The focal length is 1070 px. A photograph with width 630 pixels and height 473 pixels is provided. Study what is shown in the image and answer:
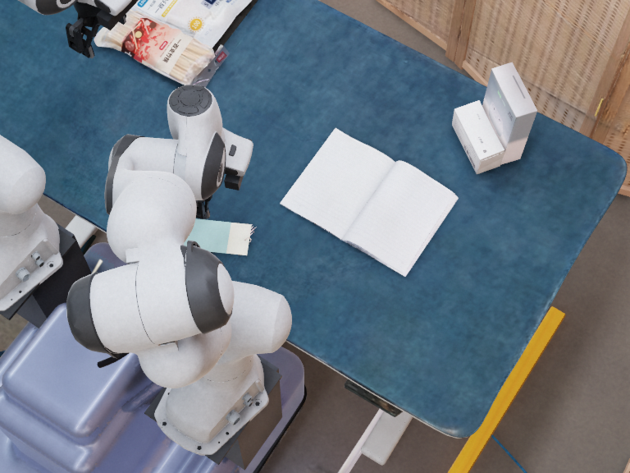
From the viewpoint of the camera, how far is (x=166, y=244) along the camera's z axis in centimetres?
139.4

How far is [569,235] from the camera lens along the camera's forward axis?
7.067 feet

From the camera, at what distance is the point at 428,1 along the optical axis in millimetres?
3083

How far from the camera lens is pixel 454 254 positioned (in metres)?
2.13

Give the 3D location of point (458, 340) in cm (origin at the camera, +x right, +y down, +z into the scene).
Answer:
(27.6, 19.9, 205.7)

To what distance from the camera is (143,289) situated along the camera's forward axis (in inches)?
53.10

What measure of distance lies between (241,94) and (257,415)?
0.69 meters

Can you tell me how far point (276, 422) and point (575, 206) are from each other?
777 mm

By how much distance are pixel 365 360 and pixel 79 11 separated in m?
0.82

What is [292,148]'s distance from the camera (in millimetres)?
2237

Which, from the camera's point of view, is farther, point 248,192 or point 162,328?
point 248,192

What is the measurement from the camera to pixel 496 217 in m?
2.17

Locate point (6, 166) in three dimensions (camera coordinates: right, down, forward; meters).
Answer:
(-0.511, -0.116, 1.774)

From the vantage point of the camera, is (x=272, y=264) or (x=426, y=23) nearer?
(x=272, y=264)

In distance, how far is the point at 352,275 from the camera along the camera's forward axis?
2.11m

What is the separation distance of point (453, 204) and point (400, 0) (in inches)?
47.05

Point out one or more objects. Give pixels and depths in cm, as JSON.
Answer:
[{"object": "white small box", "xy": [472, 121], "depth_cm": 219.3}, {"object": "open notebook", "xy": [330, 194], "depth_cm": 218.4}, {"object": "tall white box", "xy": [505, 88], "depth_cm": 208.0}]
